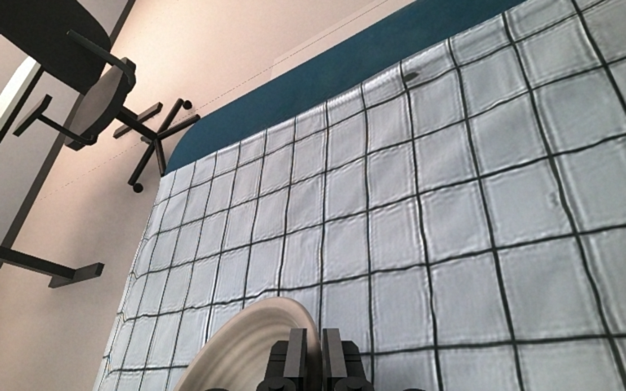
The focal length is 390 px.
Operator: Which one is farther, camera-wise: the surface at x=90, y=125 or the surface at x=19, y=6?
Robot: the surface at x=90, y=125
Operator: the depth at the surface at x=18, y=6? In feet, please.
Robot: 5.0 feet
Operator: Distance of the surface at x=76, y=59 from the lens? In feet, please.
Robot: 5.5 feet
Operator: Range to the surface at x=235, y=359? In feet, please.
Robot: 0.8 feet
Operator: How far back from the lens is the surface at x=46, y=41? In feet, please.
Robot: 5.2 feet
